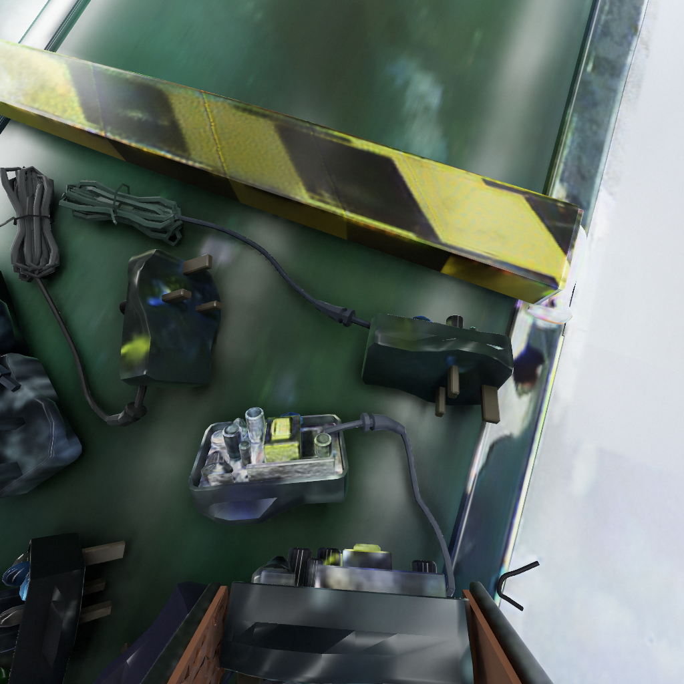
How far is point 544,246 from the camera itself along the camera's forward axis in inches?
7.47

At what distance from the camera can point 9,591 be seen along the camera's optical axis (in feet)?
0.498

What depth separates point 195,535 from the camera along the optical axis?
0.194 metres

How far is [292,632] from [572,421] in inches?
7.13

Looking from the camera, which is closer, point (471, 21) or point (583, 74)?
point (583, 74)

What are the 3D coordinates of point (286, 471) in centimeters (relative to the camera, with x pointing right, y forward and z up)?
(-2.6, 15.6, -6.0)

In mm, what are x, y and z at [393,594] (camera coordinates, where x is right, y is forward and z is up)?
(15, 98, -74)

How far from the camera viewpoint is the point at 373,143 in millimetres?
210

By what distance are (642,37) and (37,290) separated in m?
0.475

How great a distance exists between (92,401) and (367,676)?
20.4cm

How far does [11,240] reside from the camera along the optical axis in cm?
23.9

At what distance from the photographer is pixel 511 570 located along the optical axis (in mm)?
178

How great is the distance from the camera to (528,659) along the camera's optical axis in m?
0.080

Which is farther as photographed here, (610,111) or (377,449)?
(610,111)

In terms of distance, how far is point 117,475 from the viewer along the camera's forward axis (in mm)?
203

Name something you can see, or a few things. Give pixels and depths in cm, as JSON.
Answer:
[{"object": "electronic module", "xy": [286, 475], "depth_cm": 15.7}, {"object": "black module", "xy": [43, 629], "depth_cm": 14.5}, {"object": "yellow black striped barrier", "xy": [119, 108], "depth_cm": 22.6}, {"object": "dark bundled cable", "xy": [154, 221], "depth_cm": 22.3}]

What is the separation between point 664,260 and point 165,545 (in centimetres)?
35.0

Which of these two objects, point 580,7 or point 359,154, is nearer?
point 359,154
